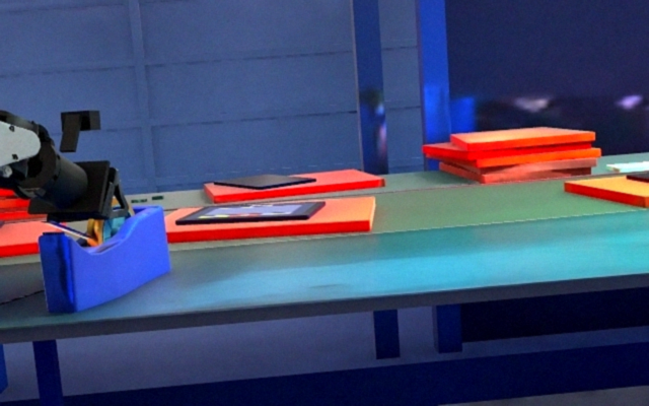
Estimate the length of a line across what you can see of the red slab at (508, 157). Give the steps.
True size ≈ 38.8 cm
Opposite edges: (443, 160), (601, 155)
Apparent size = √((601 − 443)² + (160 − 155)²) = 158 px
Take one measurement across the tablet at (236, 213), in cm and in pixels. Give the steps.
True size ≈ 25.3 cm
Opposite edges: (183, 216), (319, 210)
Apparent size = √((319 − 183)² + (216 − 210)²) = 136 px
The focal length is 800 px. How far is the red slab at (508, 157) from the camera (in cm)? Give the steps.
Distance = focal length × true size ÷ apparent size = 800 × 38.8 ÷ 158 = 196.5 cm
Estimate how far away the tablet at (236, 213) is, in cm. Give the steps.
Distance = focal length × true size ÷ apparent size = 800 × 25.3 ÷ 136 = 148.8 cm
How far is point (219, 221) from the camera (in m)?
1.42
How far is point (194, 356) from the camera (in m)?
2.82
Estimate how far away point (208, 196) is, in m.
2.02
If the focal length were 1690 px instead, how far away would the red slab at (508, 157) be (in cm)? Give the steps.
Distance = focal length × true size ÷ apparent size = 1690 × 38.8 ÷ 158 = 415.0 cm
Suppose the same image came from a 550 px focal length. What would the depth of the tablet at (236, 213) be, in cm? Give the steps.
Distance = focal length × true size ÷ apparent size = 550 × 25.3 ÷ 136 = 102.3 cm
